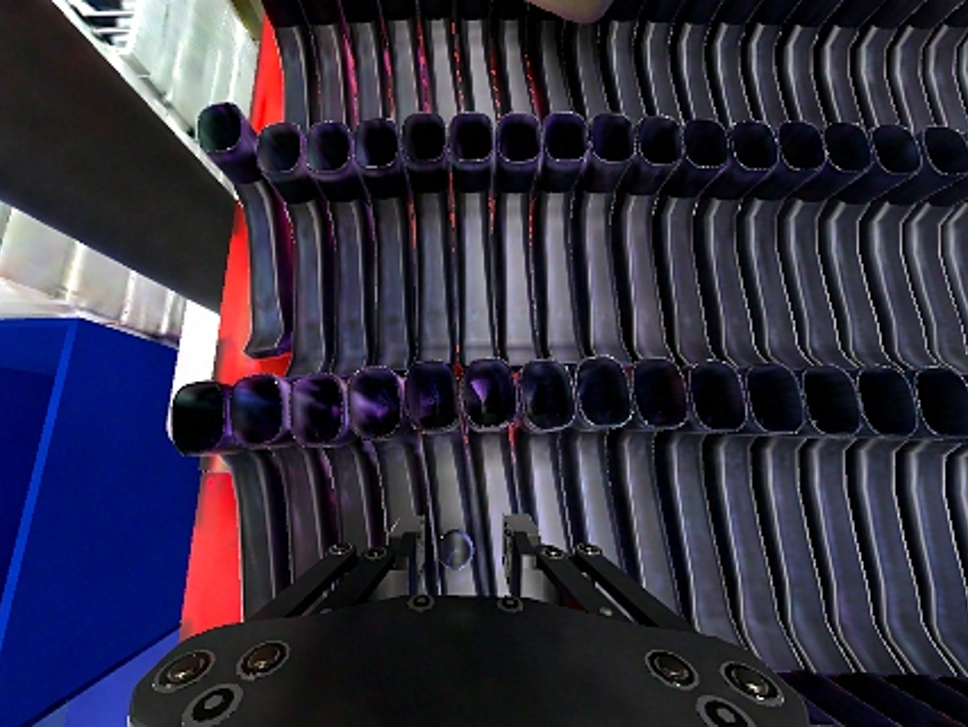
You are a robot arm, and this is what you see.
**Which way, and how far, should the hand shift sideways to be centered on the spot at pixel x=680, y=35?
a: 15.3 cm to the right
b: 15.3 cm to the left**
a

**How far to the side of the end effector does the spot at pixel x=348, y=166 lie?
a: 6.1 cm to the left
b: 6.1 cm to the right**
a

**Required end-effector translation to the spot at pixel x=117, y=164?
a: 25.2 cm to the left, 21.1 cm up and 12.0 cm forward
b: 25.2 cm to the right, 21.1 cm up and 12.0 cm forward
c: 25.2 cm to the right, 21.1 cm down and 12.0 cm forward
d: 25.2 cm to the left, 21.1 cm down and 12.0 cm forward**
a

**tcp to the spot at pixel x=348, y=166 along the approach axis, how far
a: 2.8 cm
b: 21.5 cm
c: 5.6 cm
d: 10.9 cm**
c

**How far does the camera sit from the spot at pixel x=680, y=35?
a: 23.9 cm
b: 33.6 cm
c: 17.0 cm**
a

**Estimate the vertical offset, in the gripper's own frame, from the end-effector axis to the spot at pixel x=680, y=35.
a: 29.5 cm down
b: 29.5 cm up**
b

